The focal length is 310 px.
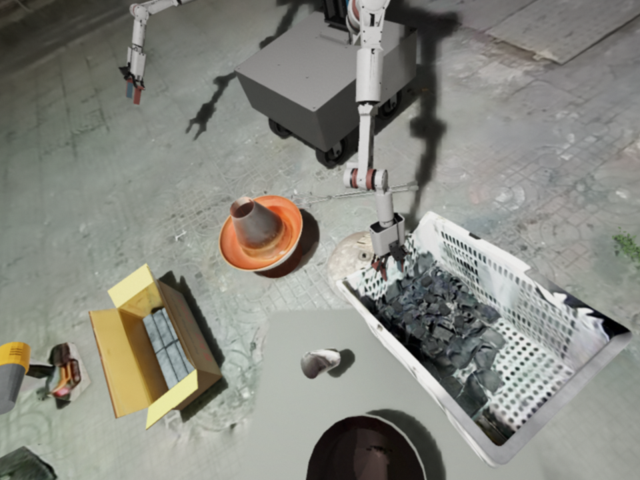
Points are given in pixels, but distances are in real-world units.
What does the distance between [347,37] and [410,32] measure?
0.250 meters

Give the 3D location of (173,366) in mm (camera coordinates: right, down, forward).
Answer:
(-524, 451, 1113)

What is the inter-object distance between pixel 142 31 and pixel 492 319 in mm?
1563

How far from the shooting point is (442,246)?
3.154 feet

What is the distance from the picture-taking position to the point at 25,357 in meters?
1.038

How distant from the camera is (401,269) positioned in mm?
883

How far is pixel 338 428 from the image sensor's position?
70.3 centimetres

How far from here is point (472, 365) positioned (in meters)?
0.860

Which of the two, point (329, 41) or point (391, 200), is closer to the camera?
point (391, 200)

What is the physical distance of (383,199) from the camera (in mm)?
693

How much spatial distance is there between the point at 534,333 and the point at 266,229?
0.834m

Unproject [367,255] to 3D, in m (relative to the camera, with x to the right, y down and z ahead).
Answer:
(0.167, 0.052, 1.078)

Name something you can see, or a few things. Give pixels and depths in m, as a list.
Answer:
- big charcoal chunk [491,381]: 0.804 m
- open cardboard box [123,361]: 1.003 m
- white plastic crate [531,379]: 0.789 m
- handheld blower [9,362]: 0.993 m
- orange hot pot [277,224]: 1.088 m
- light grey bar [160,316]: 1.230 m

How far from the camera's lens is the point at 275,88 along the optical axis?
1.220 m

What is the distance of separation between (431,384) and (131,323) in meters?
1.069

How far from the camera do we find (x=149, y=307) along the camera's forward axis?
1.241 m

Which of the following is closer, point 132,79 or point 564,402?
point 564,402

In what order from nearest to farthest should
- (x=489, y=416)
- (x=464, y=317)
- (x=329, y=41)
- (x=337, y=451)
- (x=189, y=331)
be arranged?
1. (x=337, y=451)
2. (x=489, y=416)
3. (x=464, y=317)
4. (x=189, y=331)
5. (x=329, y=41)
